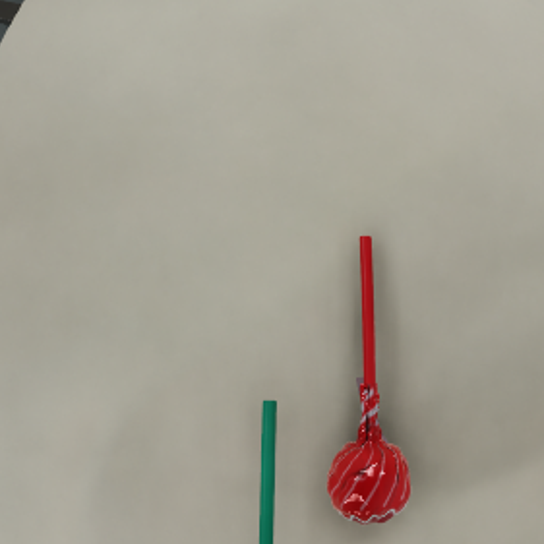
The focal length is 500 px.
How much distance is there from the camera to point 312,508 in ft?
0.52

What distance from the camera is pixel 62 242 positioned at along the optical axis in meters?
0.16

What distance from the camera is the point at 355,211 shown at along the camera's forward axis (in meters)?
0.15

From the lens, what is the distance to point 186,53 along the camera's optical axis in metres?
0.15

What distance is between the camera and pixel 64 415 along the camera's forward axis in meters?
0.16

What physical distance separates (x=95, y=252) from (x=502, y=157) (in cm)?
13.7

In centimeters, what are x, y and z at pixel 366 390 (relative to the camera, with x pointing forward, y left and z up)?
(14.6, -2.9, -3.5)

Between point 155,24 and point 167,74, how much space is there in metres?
0.02

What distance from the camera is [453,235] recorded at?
153 millimetres

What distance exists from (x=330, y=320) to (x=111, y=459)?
0.298ft

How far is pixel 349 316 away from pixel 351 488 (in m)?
0.05

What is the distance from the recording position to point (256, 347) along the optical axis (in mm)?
157

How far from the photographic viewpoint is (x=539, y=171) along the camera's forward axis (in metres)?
0.15

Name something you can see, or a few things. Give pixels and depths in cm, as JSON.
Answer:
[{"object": "red lollipop", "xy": [372, 475], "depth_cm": 13.4}]

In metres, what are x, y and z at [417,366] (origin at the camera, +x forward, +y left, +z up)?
(0.156, -0.047, -0.030)
